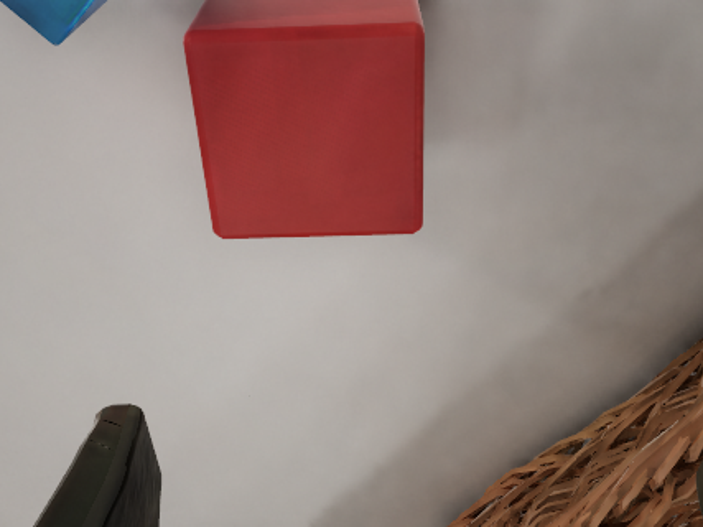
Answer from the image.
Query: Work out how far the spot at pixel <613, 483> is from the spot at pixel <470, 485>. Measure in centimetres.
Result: approx 9.3 cm
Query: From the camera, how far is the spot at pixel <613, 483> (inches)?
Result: Roughly 8.4 in from the viewpoint.
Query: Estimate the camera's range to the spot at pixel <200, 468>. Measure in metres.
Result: The depth is 0.297 m.
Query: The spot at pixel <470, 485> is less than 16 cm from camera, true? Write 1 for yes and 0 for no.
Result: 0
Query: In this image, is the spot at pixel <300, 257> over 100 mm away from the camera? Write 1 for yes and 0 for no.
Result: 1
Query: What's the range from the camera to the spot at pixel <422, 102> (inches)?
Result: About 6.5 in from the camera.
